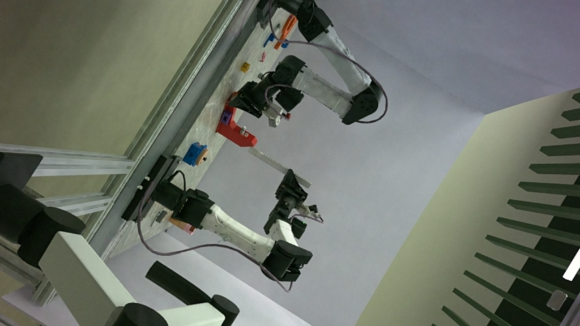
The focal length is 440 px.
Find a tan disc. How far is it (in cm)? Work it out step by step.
Location: (197, 158)
Endpoints: (191, 165), (202, 145)
Apparent size = √((202 − 191)² + (165 − 145)²) = 23 px
Physical size ≈ 7.4 cm
Depth = focal length × physical size / apparent size = 440 × 7.4 / 23 = 141.6 cm
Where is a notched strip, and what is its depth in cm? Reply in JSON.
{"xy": [251, 151], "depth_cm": 160.8}
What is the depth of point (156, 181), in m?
1.11
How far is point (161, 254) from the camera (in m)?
1.08
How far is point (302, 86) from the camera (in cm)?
127.6
